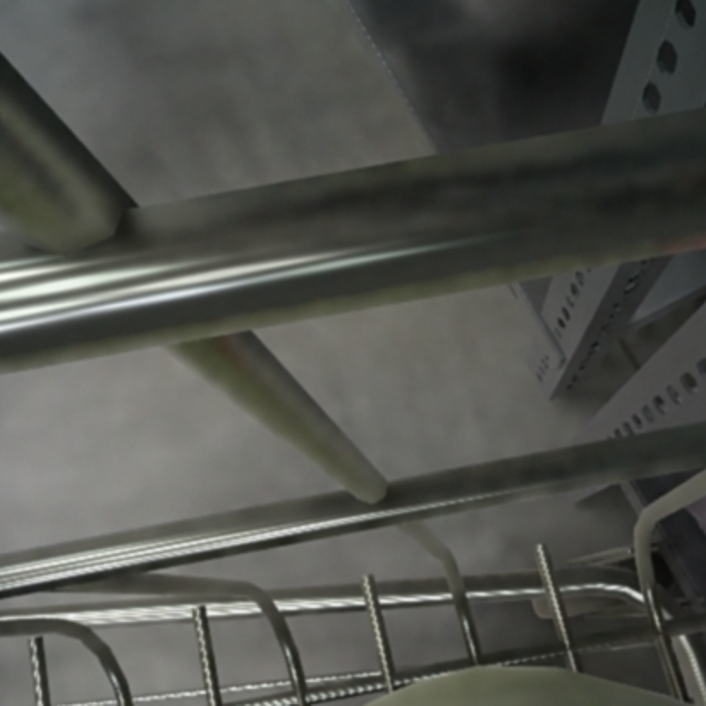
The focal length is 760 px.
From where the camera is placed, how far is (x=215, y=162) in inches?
27.33

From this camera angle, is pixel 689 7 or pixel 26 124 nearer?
pixel 26 124

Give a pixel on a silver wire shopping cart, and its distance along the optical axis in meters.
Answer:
[363,231], 0.020 meters

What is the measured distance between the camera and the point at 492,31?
0.55 m

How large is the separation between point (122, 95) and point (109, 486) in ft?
1.20

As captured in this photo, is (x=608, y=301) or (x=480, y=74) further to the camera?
(x=480, y=74)

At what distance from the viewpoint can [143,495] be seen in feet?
2.03

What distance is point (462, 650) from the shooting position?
0.56 meters

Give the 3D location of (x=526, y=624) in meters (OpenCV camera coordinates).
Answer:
(0.129, 0.201, 0.554)

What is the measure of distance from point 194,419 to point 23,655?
0.741 feet

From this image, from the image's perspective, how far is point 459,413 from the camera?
1.979 feet

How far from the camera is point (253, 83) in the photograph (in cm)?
71.2

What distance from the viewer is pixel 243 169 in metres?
0.69

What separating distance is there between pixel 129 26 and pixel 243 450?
0.43 meters

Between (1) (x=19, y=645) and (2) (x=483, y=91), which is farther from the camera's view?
(1) (x=19, y=645)

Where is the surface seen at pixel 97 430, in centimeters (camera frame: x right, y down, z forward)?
(-21.4, 6.5, 64.0)

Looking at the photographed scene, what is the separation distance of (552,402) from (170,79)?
457mm

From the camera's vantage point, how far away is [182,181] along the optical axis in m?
0.69
